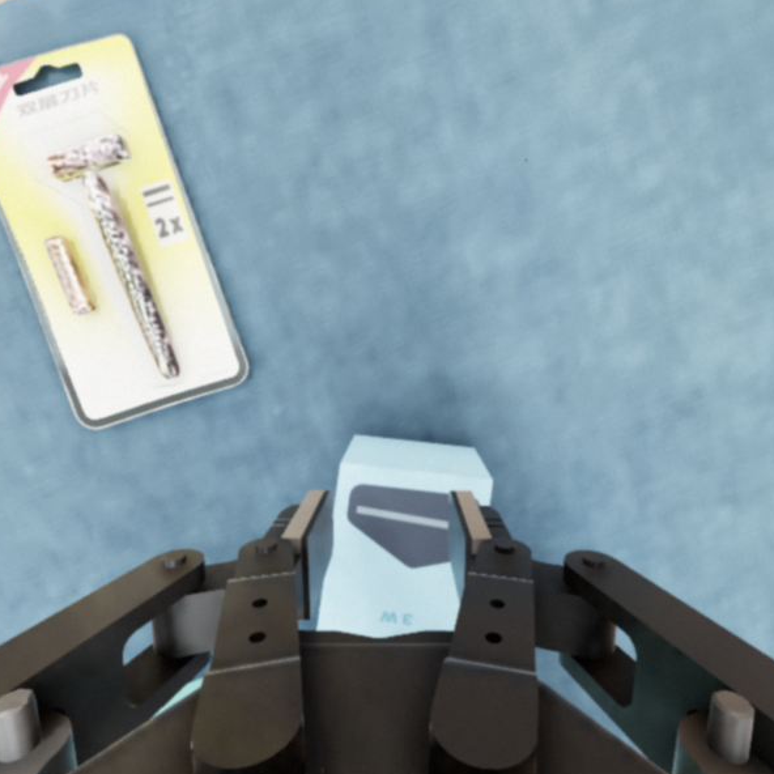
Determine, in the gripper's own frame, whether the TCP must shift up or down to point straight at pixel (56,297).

You'd move up.

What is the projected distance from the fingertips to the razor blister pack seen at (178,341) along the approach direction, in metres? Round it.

About 0.13 m.

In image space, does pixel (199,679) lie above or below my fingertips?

Pixel (199,679) appears below the fingertips in the picture.

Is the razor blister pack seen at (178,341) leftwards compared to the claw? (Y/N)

Y.

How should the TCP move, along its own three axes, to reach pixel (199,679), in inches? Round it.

You'd move 5 in to the left, 6 in down and 5 in forward.

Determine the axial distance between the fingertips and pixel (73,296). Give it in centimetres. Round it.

It's 12 cm.

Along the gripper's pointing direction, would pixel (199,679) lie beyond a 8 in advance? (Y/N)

N.

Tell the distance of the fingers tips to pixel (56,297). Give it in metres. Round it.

0.24 m, roughly.

